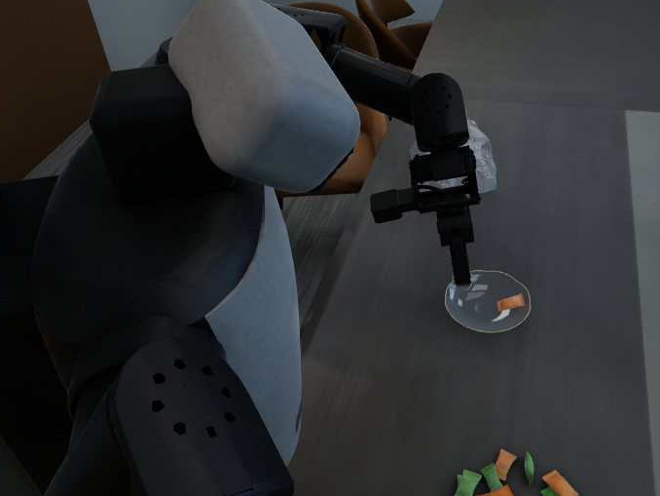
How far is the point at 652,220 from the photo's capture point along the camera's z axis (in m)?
1.35

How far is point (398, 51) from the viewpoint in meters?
2.28

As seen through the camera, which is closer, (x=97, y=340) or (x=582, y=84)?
(x=97, y=340)

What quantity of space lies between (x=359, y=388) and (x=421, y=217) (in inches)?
18.09

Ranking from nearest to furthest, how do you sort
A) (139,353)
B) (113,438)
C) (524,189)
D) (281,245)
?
(113,438) < (139,353) < (281,245) < (524,189)

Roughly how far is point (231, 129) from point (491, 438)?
0.76m

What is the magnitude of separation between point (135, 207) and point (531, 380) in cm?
78.9

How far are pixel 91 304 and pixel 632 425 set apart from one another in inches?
34.17

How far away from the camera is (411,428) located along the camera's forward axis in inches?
41.50

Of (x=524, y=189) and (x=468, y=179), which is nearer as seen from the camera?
(x=468, y=179)

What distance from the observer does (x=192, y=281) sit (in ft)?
1.53

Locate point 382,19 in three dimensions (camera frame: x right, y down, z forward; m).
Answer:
(0.207, -0.909, 2.585)

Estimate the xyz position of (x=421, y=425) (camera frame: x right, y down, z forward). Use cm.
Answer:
(14.4, 27.8, 105.6)

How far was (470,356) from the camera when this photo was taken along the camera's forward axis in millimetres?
1145

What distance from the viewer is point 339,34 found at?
1024 millimetres

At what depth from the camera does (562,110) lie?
1.71m

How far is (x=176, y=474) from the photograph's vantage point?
1.145 feet

